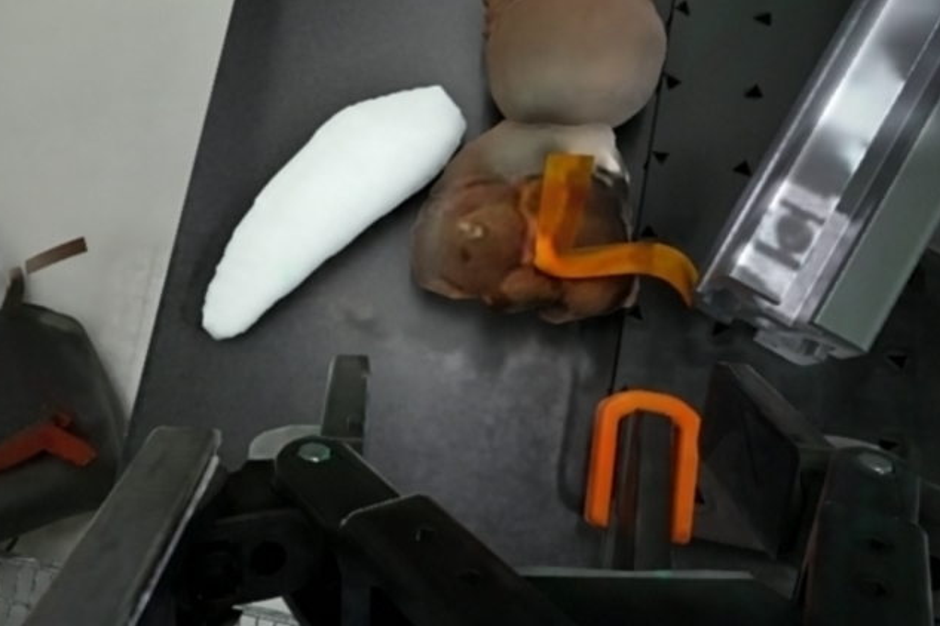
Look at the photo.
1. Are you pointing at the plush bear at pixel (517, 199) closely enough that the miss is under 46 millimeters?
Yes.
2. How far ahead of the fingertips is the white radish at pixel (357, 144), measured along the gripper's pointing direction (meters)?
0.091 meters.
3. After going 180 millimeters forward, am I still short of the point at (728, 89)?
No.
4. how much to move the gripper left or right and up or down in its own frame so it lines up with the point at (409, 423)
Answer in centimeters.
2.5 centimeters to the left, 4.7 centimeters down.
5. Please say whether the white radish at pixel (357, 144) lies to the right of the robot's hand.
No.
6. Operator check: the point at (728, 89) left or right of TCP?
Right.
